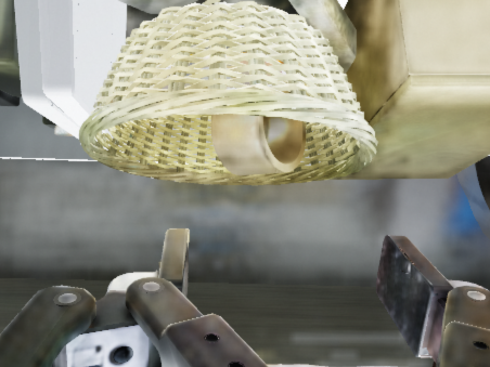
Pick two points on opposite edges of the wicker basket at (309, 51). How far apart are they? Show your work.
True size ≈ 12.6 cm
Edges: (98, 92), (354, 92)
Apparent size = 354 - 98 = 256 px
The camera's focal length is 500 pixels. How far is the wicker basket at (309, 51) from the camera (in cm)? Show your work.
Depth = focal length × true size / apparent size = 500 × 12.6 / 256 = 24.6 cm
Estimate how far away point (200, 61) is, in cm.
21.1
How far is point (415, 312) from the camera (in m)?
0.137
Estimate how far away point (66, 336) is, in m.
0.102
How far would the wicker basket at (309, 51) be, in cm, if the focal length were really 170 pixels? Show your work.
Depth = focal length × true size / apparent size = 170 × 12.6 / 256 = 8.4 cm
